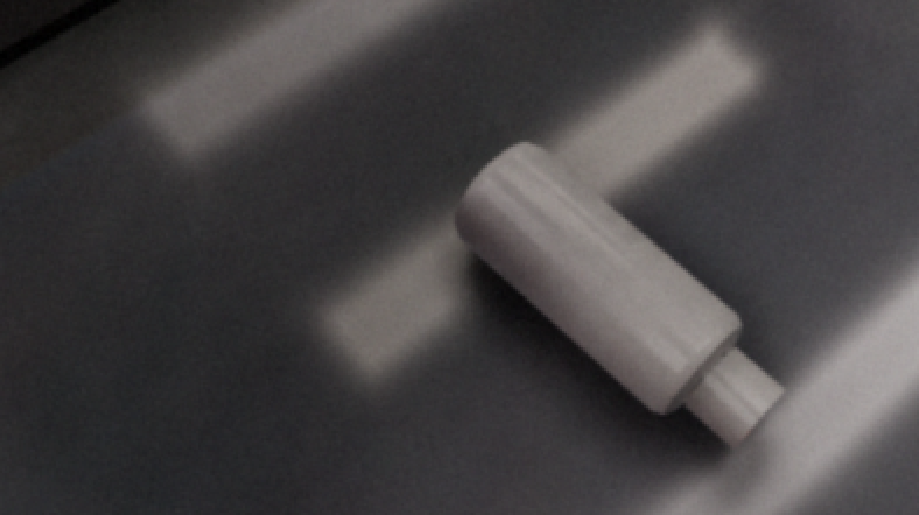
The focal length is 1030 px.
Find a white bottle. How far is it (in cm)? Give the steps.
Location: (591, 266)
Opposite edges: (478, 177), (760, 419)
Size in the image = sqrt((760 - 478)**2 + (419 - 177)**2) = 372 px
True size ~ 8.4 cm
Depth = focal length * true size / size in the image = 1030 * 8.4 / 372 = 23.3 cm
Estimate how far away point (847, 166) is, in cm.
28.1
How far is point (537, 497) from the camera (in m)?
0.240
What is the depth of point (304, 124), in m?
0.272
